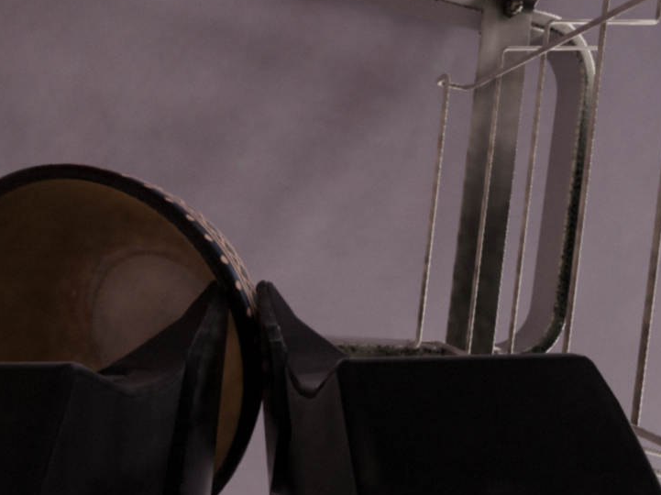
The along-axis distance from the fingertips to the silver dish rack seen at column 471, row 323 works out to 0.025m.
In the photo, the silver dish rack seen at column 471, row 323 is found to the right of the gripper.
